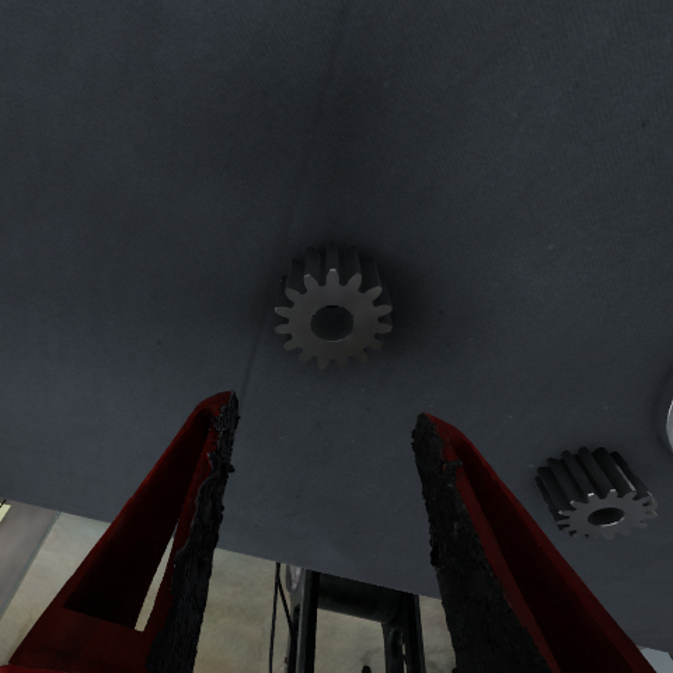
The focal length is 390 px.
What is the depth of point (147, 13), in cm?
11.5
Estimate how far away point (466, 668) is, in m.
0.061
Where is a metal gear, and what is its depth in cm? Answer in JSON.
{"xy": [372, 318], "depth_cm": 13.7}
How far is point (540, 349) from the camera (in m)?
0.166
